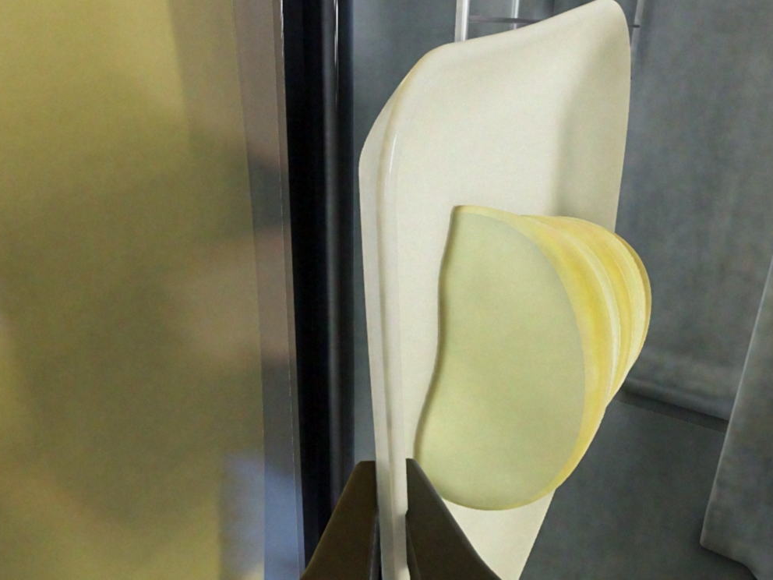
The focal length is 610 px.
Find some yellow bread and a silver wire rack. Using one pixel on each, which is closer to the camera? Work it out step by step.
Yellow bread: at (543, 393), depth ≈ 10.4 cm
Silver wire rack: at (462, 34), depth ≈ 15.1 cm
Compare the depths: 10.4 < 15.1
Answer: yellow bread
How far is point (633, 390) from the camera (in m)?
0.37
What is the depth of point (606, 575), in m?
0.24
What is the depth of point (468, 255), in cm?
10.8
